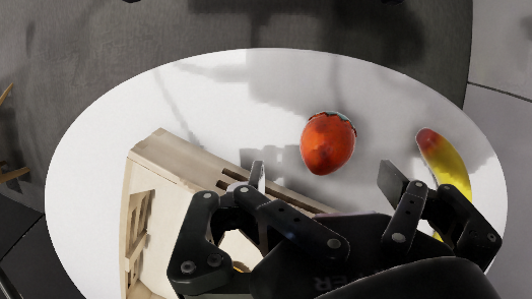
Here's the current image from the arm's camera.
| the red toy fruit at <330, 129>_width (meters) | 0.047 |
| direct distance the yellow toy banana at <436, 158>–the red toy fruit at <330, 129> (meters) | 0.107 |
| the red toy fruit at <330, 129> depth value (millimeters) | 156 |
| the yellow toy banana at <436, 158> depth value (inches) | 6.8 |
